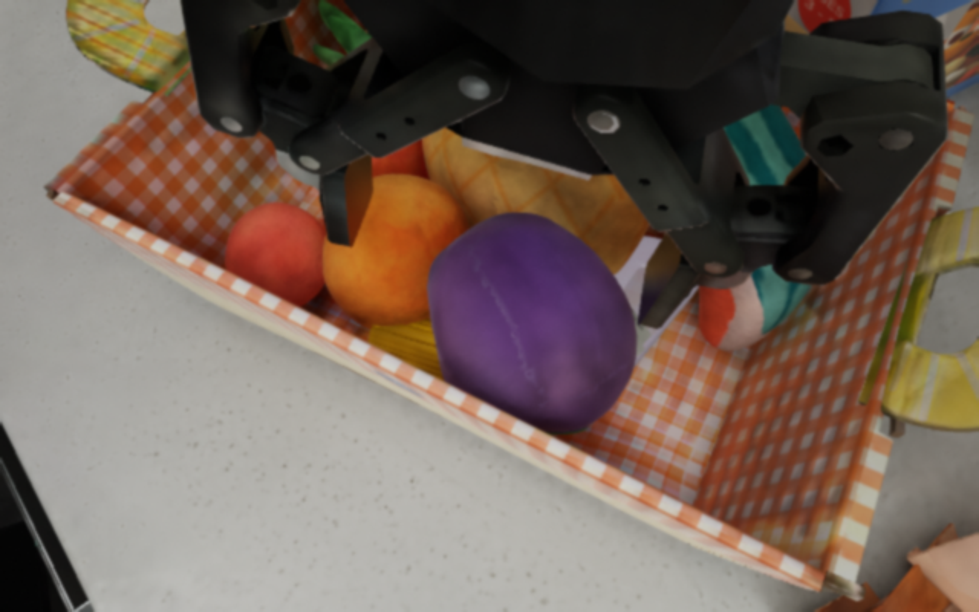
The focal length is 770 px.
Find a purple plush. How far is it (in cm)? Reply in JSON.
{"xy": [510, 314], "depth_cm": 22.1}
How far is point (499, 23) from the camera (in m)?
0.106
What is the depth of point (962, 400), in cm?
20.4
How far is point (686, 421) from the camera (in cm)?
31.1
